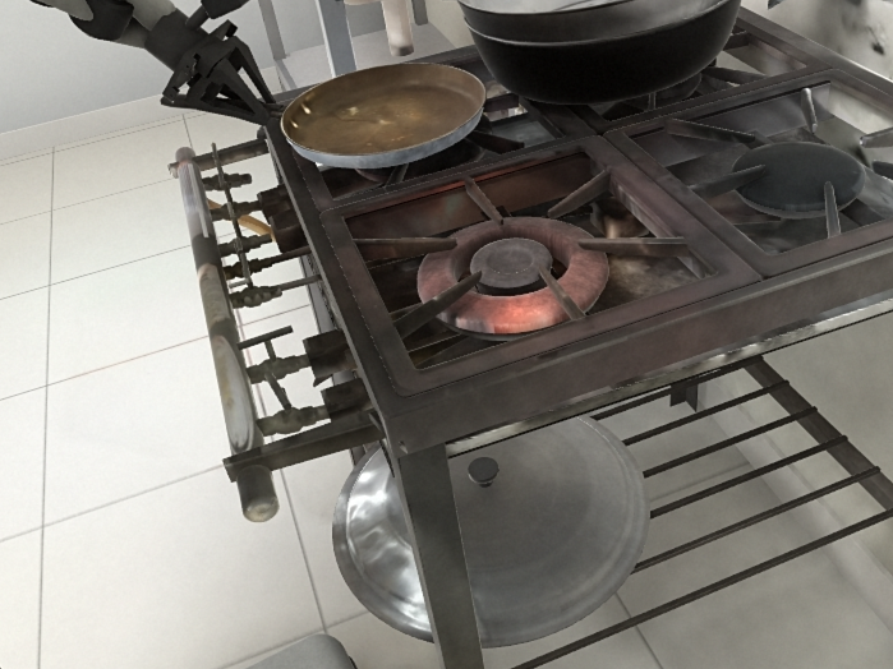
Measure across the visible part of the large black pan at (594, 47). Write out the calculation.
Real size ≈ 26.8 cm
Edges: (488, 68), (735, 21)
Apparent size = √((735 - 488)² + (68 - 21)²) = 251 px
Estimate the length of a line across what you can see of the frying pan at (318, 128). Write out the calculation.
Real size ≈ 22.2 cm
Edges: (284, 136), (486, 95)
Apparent size = √((486 - 284)² + (136 - 95)²) = 206 px
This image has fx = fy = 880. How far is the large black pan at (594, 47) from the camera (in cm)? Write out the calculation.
Distance = focal length × real size / apparent size = 880 × 26.8 / 251 = 94.0 cm
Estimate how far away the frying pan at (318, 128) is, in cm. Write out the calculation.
Distance = focal length × real size / apparent size = 880 × 22.2 / 206 = 94.8 cm
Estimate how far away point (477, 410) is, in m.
0.66
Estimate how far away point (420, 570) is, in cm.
76.4
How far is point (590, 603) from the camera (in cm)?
104.9
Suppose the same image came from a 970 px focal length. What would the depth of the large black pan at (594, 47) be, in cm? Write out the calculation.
Distance = focal length × real size / apparent size = 970 × 26.8 / 251 = 103.6 cm
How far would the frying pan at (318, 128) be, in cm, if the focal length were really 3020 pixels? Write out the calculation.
Distance = focal length × real size / apparent size = 3020 × 22.2 / 206 = 325.5 cm
